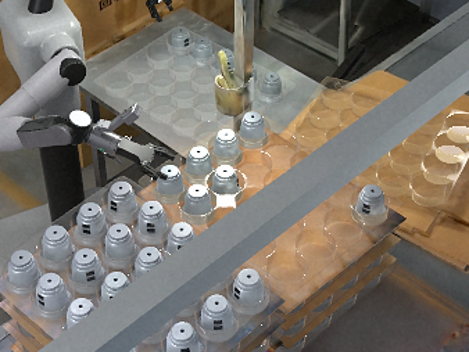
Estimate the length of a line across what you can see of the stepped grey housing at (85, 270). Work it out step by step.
True size ≈ 7.9 cm
Edge pixels: (76, 252), (91, 282)
Size in the image = √((91 - 76)² + (282 - 252)²) = 34 px
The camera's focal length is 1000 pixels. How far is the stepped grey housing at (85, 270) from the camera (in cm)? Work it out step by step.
Distance = focal length × true size / size in the image = 1000 × 7.9 / 34 = 232.4 cm
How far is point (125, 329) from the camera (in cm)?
101.2
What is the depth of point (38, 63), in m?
2.925
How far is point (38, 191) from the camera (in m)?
4.208
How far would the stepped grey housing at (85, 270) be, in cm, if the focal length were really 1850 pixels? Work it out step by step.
Distance = focal length × true size / size in the image = 1850 × 7.9 / 34 = 429.9 cm
